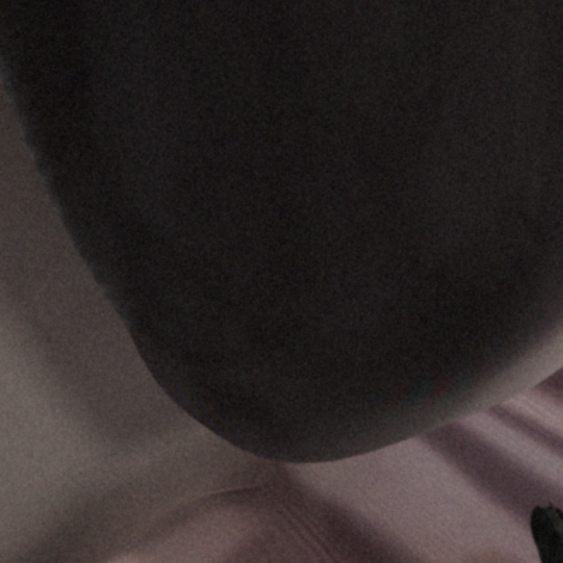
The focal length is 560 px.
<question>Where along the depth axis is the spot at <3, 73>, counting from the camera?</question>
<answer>117 millimeters</answer>
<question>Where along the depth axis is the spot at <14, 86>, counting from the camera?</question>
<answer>113 millimeters</answer>
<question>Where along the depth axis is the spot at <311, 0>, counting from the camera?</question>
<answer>76 millimeters</answer>
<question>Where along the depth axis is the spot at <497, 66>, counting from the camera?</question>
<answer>86 millimeters</answer>
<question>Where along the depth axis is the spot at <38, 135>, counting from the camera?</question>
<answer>118 millimeters</answer>
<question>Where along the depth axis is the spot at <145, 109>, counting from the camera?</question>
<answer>93 millimeters</answer>
